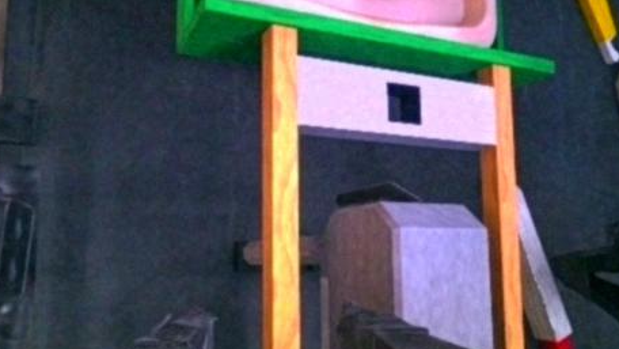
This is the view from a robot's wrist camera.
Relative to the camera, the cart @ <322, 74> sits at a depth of 21cm.
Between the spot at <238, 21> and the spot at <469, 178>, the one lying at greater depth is the spot at <469, 178>.
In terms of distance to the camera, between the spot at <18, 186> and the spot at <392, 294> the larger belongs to the spot at <18, 186>.
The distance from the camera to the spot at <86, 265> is 27cm.
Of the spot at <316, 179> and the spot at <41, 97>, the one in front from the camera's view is the spot at <41, 97>.
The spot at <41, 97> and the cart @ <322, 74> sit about 16cm from each other.
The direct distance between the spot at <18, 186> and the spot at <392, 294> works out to 20cm.
